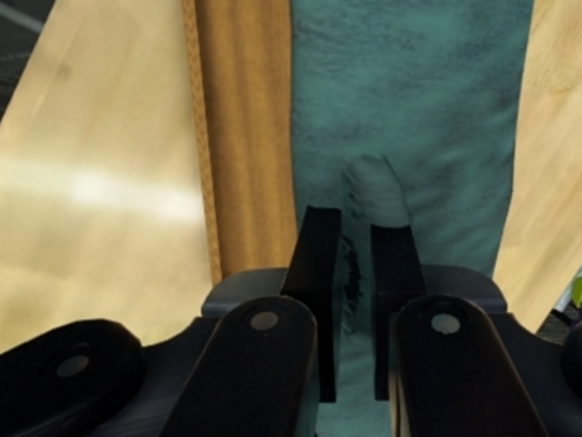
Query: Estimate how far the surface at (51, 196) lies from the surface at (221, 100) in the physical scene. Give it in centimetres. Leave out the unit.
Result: 14.1
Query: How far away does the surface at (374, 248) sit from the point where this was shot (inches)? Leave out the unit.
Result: 2.6
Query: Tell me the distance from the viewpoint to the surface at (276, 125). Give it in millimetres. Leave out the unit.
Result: 328
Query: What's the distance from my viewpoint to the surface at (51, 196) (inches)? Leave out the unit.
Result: 13.2
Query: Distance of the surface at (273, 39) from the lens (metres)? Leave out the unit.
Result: 0.299
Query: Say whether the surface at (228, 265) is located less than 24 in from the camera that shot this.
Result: Yes
